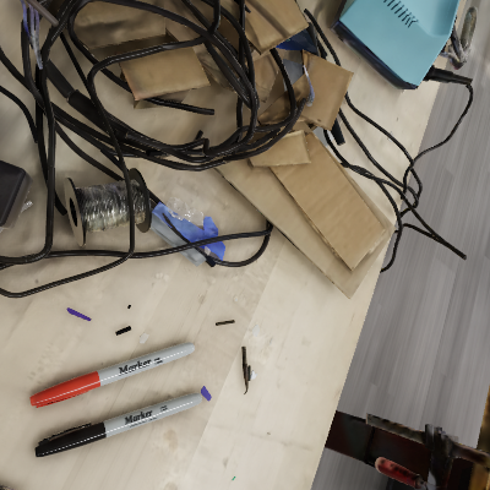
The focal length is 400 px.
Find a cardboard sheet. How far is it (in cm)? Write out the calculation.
Pixel: (352, 227)
Endpoints: (301, 164), (368, 250)
Size in pixels = √((368 − 301)² + (250 − 164)²) = 109 px
Real size ≈ 12.1 cm
Depth = focal length × real size / size in pixels = 400 × 12.1 / 109 = 44.4 cm
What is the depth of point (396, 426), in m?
0.687
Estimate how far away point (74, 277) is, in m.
0.297
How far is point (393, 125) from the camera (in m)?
0.540
